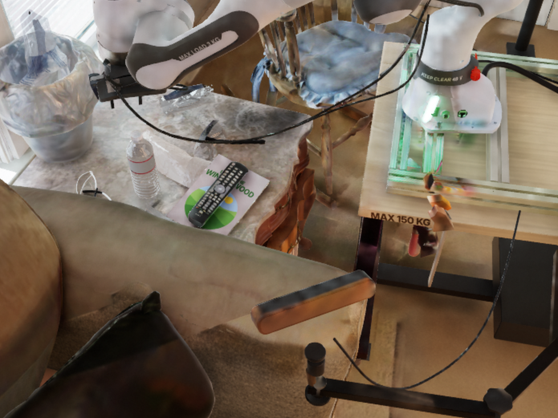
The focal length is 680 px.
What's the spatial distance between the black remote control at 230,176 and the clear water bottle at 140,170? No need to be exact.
0.2 meters.
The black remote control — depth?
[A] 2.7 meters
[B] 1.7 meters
B
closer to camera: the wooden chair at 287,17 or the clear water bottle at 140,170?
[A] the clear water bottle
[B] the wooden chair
A
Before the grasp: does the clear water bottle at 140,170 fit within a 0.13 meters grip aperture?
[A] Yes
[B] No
A
